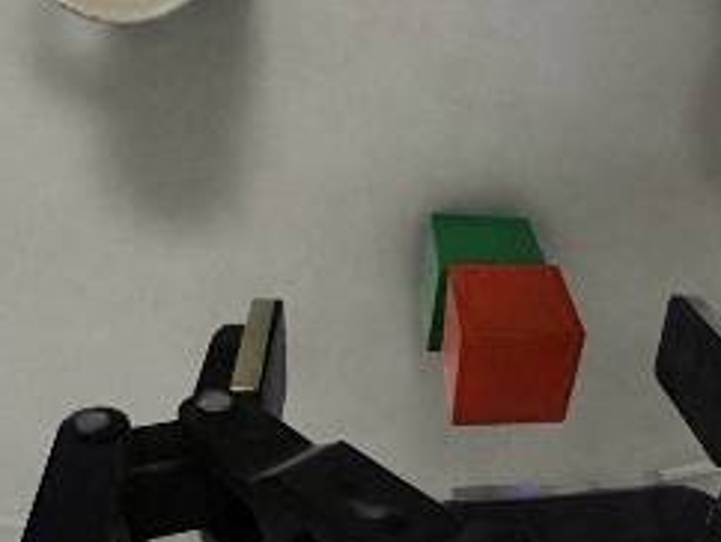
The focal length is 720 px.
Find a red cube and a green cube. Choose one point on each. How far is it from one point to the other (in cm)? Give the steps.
Red cube: pixel (516, 320), depth: about 27.5 cm
Green cube: pixel (484, 248), depth: about 32.6 cm
Difference in the image plane: about 2.7 cm
Depth difference = 32.6 - 27.5 = 5.1 cm
Total distance = sqrt(difference in the image plane^2 + depth difference^2) = sqrt(2.7^2 + 5.1^2) = 5.8 cm
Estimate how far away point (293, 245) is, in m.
0.367
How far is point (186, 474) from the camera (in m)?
0.103
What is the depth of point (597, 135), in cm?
33.3
